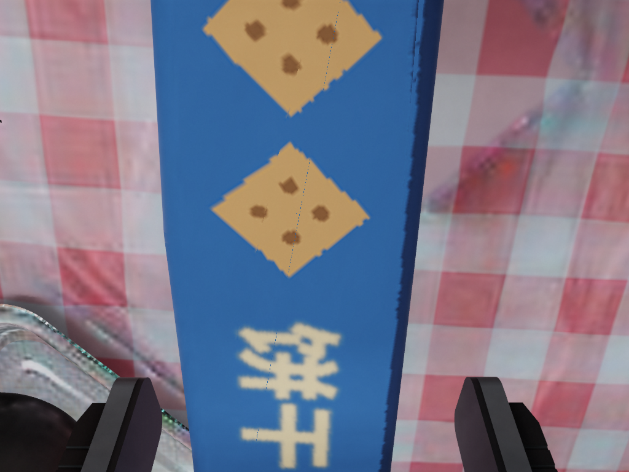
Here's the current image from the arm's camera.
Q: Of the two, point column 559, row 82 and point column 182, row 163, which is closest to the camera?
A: Point column 182, row 163.
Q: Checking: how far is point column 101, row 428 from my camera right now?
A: 10.5 centimetres.
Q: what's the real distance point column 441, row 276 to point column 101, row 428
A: 18.3 centimetres.
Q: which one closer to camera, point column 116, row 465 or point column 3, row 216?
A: Point column 116, row 465.
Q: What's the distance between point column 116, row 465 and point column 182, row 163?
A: 6.2 centimetres.
